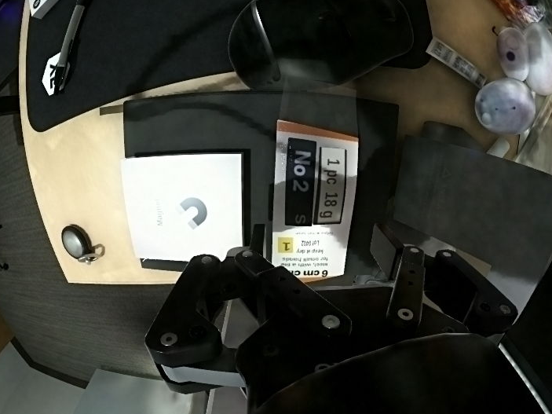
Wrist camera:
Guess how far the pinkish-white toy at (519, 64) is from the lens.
12.4 cm
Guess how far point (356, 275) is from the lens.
20.9 cm
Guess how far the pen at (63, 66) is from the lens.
14.7 cm
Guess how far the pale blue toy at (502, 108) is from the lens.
14.1 cm
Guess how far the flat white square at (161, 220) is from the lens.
17.8 cm
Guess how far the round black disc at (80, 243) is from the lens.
20.7 cm
